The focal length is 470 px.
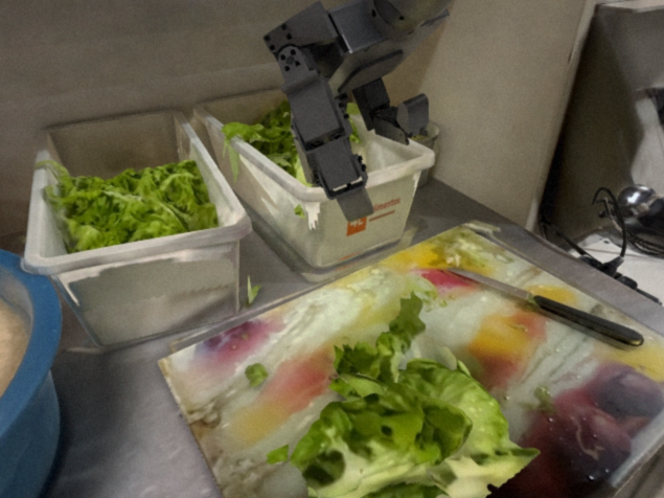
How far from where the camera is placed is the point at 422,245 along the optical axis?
57.7 centimetres

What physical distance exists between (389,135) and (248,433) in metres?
0.288

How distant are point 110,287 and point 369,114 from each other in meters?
0.286

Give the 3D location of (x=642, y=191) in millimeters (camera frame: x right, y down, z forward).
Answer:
(466, -85, 703)

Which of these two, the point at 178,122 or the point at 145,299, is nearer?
the point at 145,299

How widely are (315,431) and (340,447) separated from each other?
0.061 ft

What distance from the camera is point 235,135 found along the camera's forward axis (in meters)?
0.557

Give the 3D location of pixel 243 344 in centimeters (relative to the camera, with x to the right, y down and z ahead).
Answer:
(-8.4, 9.0, 44.3)

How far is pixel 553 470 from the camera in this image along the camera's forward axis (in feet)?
1.110

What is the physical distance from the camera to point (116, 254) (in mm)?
378

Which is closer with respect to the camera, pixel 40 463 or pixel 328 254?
pixel 40 463

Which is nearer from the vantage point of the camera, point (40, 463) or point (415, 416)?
point (415, 416)

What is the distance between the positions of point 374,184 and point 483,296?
16.5 cm

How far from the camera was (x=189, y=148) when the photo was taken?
0.585m

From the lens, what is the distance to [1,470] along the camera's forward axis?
0.924 ft

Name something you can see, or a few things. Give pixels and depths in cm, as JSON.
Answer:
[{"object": "green lettuce leaf", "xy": [407, 339], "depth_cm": 38.4}, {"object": "black handled knife", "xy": [501, 287], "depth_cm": 50.2}]

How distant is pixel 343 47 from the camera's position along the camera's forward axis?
325mm

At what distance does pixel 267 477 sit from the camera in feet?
1.102
